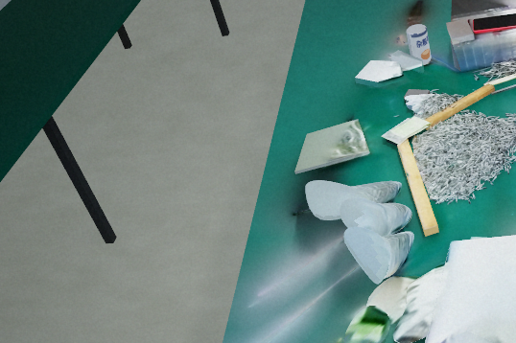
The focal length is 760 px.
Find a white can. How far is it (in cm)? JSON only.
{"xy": [424, 52], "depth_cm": 251.1}
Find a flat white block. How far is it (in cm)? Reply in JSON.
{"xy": [392, 75], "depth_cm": 249.1}
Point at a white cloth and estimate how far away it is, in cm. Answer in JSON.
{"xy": [417, 303], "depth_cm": 172.1}
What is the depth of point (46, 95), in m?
3.079
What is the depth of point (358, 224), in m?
1.769
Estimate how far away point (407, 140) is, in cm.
219.5
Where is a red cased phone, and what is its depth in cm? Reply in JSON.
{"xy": [501, 21], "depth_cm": 240.0}
